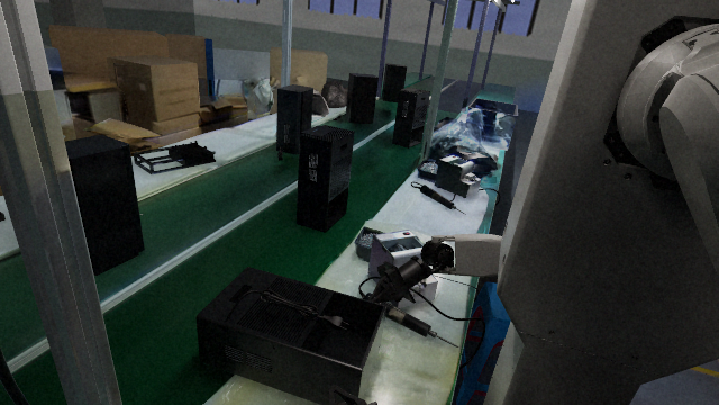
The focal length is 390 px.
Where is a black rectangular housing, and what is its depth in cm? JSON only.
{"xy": [255, 317], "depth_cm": 80.9}
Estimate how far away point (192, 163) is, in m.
1.87
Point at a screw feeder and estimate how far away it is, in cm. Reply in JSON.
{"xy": [454, 171], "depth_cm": 185.1}
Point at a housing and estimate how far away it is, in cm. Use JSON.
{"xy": [412, 116], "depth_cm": 251.4}
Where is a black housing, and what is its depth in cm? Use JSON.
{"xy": [334, 165], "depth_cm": 140.5}
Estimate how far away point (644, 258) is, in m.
0.48
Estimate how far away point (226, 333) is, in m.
0.78
